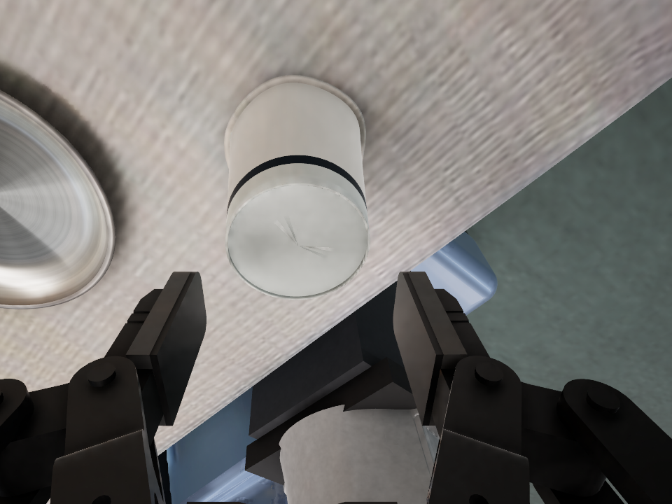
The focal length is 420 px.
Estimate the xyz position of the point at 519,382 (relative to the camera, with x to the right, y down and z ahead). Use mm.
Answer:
(35, 25, 82)

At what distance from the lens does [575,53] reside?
7.65 inches

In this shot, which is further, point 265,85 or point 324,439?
point 324,439

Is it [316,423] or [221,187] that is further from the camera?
[316,423]

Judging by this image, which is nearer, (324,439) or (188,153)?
(188,153)

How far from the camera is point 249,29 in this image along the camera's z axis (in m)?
0.174

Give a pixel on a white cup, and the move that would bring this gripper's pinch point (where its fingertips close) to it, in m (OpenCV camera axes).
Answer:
(280, 123), offset (-0.011, -0.064, 0.037)

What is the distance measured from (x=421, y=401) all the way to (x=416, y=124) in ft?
0.480

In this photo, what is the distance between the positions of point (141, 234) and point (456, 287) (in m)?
0.758

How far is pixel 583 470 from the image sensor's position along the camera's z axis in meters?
0.079

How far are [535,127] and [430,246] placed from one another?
0.272 ft

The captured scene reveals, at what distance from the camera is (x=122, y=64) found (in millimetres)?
177

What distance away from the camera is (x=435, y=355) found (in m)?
0.089

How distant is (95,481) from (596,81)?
241 millimetres

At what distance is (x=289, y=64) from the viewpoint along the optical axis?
18.4 cm

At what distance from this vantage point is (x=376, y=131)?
207 millimetres

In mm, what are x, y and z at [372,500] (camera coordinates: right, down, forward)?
(23, 165, 278)

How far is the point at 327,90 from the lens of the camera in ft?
0.623
